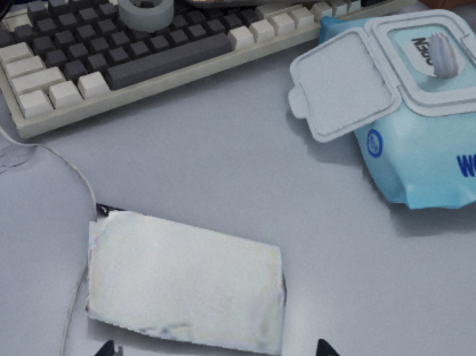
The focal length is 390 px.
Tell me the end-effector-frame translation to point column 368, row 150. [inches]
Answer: 4.6 inches right, 0.4 inches down, 7.8 inches forward.
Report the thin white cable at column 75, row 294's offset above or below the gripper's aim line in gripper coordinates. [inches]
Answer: 2.6 inches down.
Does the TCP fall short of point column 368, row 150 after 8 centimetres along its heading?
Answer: Yes.
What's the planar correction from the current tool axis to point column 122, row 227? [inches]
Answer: 2.2 inches left, 1.6 inches down.
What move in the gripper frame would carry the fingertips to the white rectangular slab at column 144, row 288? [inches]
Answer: 1.5 inches left, 2.3 inches down, 3.9 inches forward.
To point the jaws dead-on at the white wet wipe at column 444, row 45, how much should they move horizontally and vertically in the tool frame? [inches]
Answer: 6.1 inches right, 2.4 inches up.
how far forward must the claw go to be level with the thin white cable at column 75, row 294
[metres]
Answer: 0.102 metres.
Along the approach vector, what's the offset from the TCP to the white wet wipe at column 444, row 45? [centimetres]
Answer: 20.1 centimetres.
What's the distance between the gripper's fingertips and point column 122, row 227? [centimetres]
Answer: 15.0 centimetres.
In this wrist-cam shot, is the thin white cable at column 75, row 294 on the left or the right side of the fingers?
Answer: Left.
